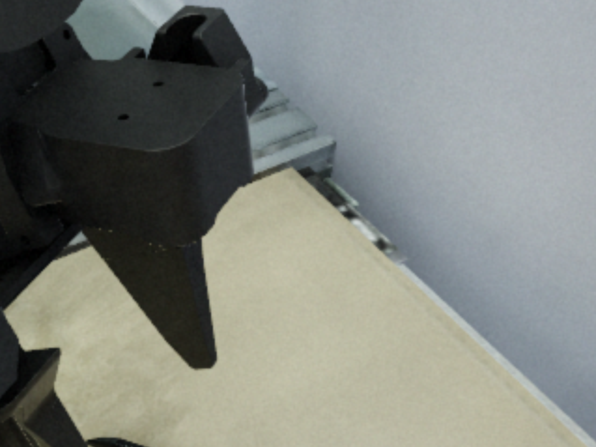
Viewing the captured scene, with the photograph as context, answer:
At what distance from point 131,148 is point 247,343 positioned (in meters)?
0.293

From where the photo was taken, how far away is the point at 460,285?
656mm

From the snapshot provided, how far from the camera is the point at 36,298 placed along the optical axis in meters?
0.584

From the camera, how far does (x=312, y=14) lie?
2.237 feet

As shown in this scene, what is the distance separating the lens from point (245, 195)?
26.06 inches

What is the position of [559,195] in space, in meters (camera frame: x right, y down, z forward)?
(0.128, -0.014, 0.568)

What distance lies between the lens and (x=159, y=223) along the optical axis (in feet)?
1.010

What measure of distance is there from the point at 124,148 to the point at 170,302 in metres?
0.127

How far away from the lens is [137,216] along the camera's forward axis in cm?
30.9

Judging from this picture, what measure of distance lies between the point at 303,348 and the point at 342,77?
181mm

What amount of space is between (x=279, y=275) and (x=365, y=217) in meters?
0.112

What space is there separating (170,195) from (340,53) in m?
0.386

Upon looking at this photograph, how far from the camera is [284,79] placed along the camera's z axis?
73.0cm

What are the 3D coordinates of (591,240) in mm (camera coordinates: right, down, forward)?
(142, 8, 561)

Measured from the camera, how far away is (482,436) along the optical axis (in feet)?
1.808

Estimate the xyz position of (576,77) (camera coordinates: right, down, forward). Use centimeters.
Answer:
(12.7, -6.7, 53.3)

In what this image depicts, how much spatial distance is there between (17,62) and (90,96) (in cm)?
2.5

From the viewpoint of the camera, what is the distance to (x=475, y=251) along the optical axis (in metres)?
0.635
